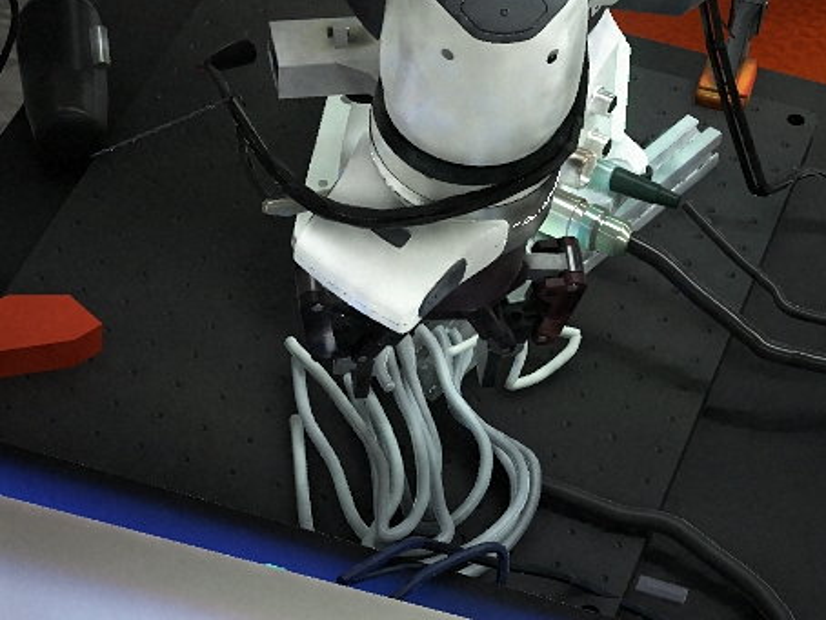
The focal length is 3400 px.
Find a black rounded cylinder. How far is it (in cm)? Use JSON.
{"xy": [60, 111], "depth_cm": 193.7}
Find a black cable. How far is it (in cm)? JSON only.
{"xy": [644, 248], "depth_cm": 182.3}
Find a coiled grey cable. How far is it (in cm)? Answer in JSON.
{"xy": [388, 453], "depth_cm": 175.4}
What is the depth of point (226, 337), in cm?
184.8
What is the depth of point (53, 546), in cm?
154.6
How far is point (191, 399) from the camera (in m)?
1.810
